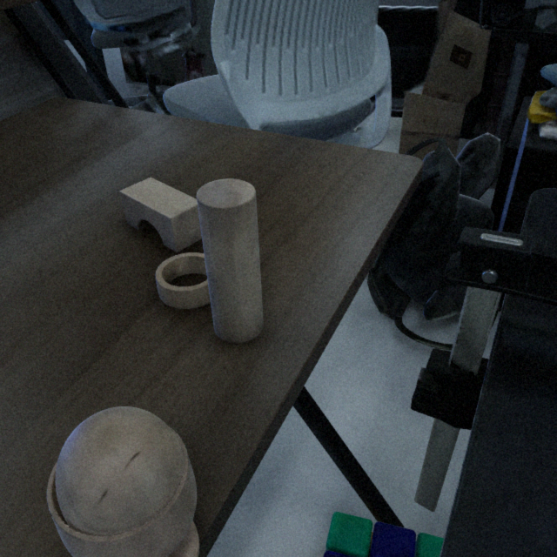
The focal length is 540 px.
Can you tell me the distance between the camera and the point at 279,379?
28.6cm

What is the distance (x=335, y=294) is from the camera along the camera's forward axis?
0.342 metres

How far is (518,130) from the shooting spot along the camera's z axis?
158.3 cm

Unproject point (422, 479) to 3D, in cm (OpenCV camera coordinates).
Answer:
(10.8, 15.0, 40.2)

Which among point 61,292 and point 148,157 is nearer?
point 61,292

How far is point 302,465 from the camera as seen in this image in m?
1.038

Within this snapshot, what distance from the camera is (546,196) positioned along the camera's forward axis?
38.7 cm

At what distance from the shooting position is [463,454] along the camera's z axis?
41.22 inches

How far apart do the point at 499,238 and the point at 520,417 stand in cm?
8.6

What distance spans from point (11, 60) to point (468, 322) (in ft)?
1.973

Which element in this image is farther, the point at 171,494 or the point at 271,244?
the point at 271,244

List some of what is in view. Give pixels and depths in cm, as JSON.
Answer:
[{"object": "wooden egg", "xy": [135, 482], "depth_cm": 16.2}, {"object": "wooden ring", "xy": [171, 296], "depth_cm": 32.8}, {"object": "wooden column", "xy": [230, 201], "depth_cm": 25.7}, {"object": "wooden arch block", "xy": [150, 204], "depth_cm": 37.9}]

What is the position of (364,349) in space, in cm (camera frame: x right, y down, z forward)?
(20.5, 16.9, 128.3)

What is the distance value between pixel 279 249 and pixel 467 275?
14.6cm

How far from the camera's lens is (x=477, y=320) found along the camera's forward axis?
293mm

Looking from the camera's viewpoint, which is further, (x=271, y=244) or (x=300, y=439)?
(x=300, y=439)

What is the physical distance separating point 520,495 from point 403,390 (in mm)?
1004

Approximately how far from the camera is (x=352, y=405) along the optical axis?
1.151 m
